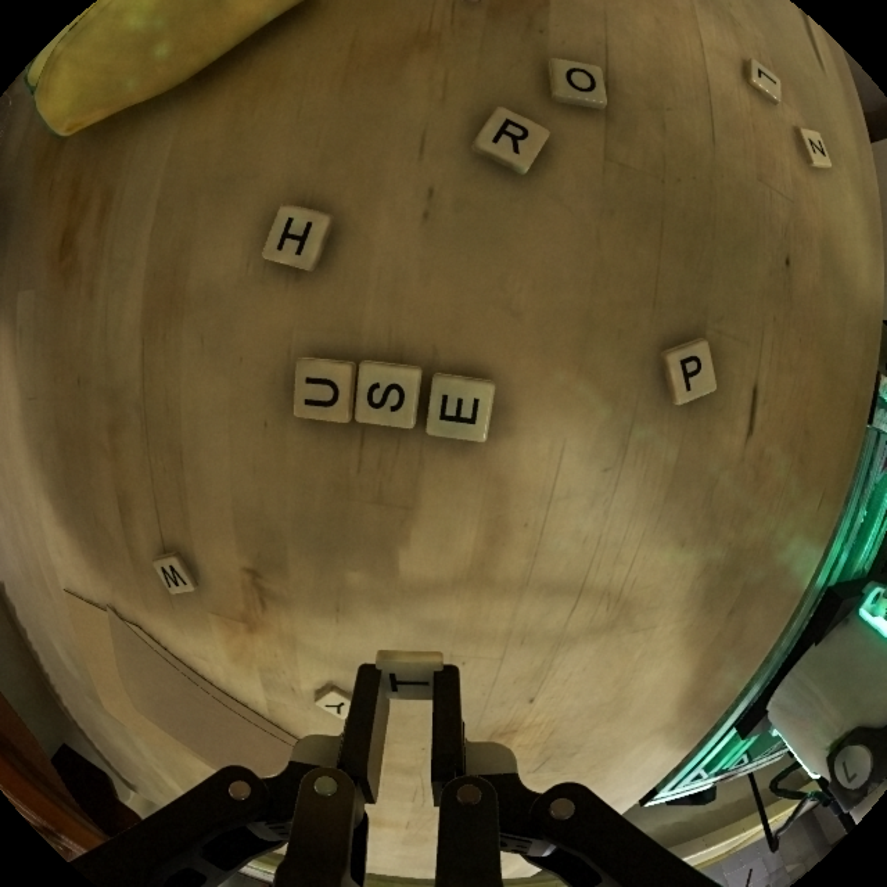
TCP lateral offset to the brown paper @ (x=124, y=654)	198 millimeters left.
wrist image vertical delta from the tool axis to the brown paper @ (x=124, y=654)	79 millimeters down.
the brown paper @ (x=124, y=654) depth along approach from the fingertips	44 millimeters.
